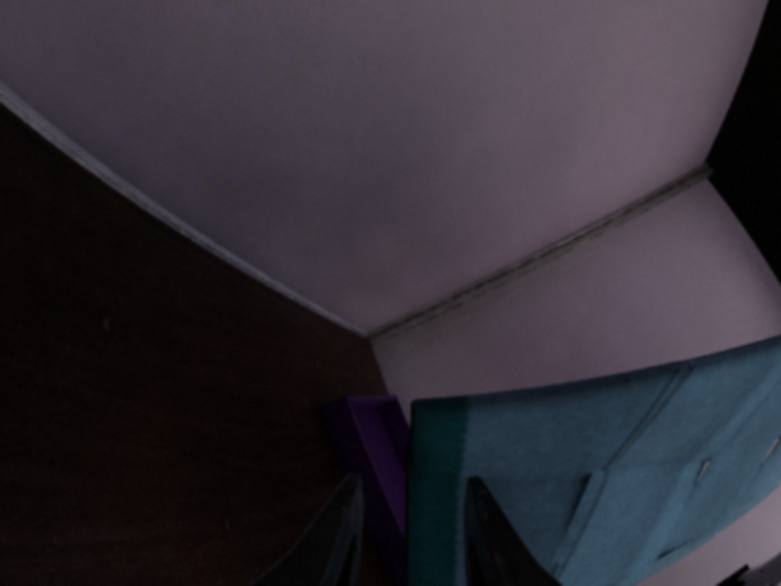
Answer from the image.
To reach the point at x=147, y=86, how far do I go left or right, up or down, forward or back, in metres?
0.237 m left, 0.139 m up, 0.227 m forward

Gripper fingertips — closer to the point at x=678, y=453 or the point at x=277, y=132?
the point at x=678, y=453

